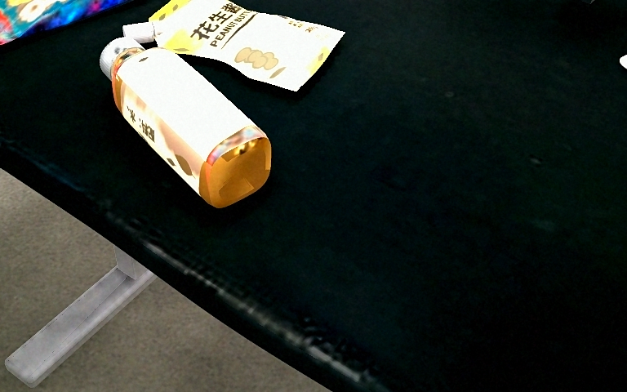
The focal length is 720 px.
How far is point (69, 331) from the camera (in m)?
1.27
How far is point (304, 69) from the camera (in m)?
0.66
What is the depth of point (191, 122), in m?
0.53
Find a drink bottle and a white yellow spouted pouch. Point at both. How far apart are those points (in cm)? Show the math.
Drink bottle: at (194, 128), depth ≈ 52.5 cm
White yellow spouted pouch: at (230, 25), depth ≈ 69.0 cm
Offset in the image plane ≈ 11.4 cm
Depth offset = 69.0 - 52.5 = 16.5 cm
Distance = √(offset in the image plane² + depth offset²) = √(11.4² + 16.5²) = 20.1 cm
